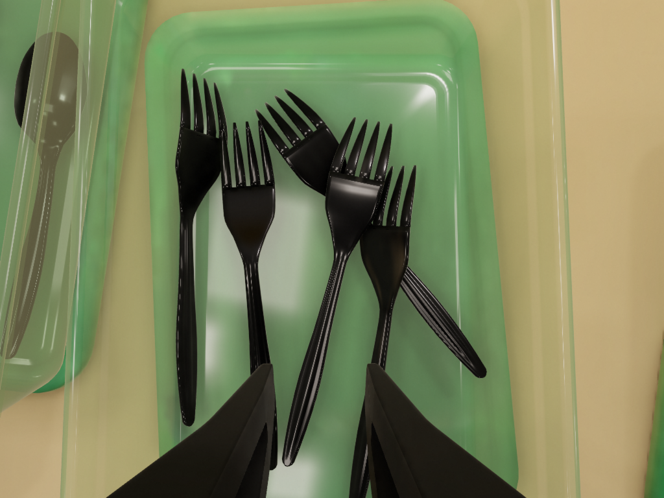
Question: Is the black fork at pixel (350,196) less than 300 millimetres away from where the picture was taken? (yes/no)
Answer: Yes.

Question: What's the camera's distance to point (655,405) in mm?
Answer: Approximately 192 millimetres.

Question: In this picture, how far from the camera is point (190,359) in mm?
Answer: Approximately 180 millimetres.

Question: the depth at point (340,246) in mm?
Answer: Approximately 185 millimetres.

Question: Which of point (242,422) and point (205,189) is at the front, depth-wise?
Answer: Point (242,422).

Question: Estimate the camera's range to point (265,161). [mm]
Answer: Approximately 189 millimetres.

